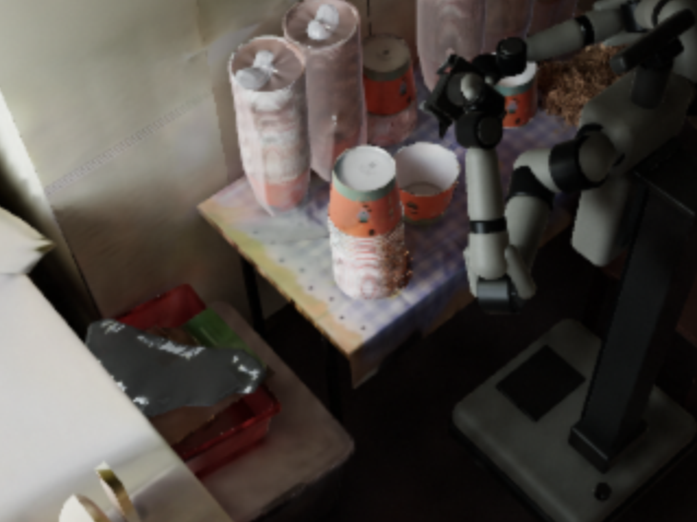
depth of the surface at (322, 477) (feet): 8.6
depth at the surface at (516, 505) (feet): 9.6
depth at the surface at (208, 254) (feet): 9.3
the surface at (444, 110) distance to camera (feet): 6.3
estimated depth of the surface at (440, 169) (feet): 8.6
